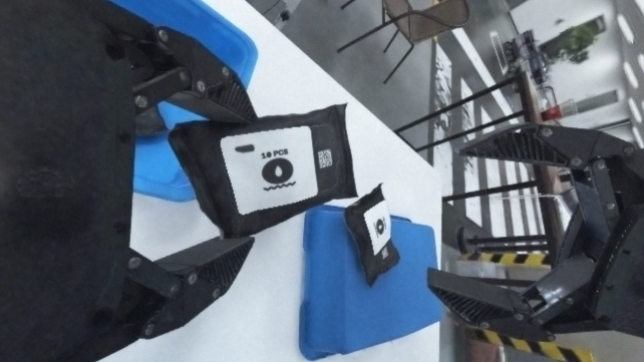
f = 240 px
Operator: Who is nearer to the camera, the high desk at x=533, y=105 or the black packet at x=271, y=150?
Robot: Going with the black packet.
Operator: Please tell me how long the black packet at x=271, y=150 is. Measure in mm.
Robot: Best guess, 126 mm.
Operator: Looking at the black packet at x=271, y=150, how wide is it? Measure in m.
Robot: Just about 0.081 m.
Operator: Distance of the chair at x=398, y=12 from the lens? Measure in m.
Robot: Close to 1.677 m.
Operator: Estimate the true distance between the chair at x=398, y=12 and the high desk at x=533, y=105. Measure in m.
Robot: Somewhere around 1.075 m.
